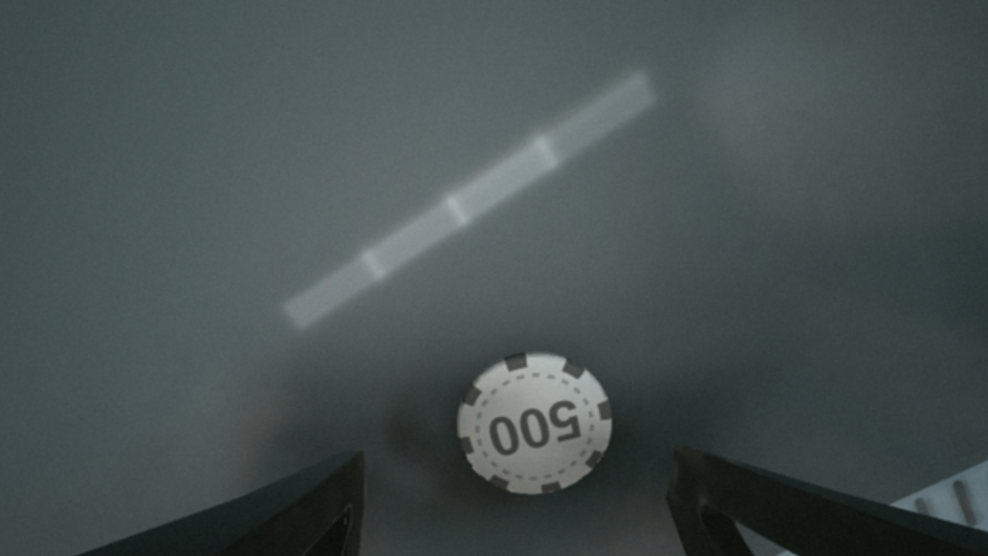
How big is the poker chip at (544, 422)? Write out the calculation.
Real span ≈ 3.9 cm
Opposite edges: (457, 422), (611, 422)
Span in the image = 611 - 457 = 154 px
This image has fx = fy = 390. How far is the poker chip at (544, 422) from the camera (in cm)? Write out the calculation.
Distance = focal length * real span / span in the image = 390 * 3.9 / 154 = 9.9 cm
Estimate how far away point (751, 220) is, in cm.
9.1
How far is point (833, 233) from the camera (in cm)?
9.1
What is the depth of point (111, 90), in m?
0.09
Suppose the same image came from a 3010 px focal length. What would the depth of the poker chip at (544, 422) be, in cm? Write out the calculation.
Distance = focal length * real span / span in the image = 3010 * 3.9 / 154 = 76.2 cm
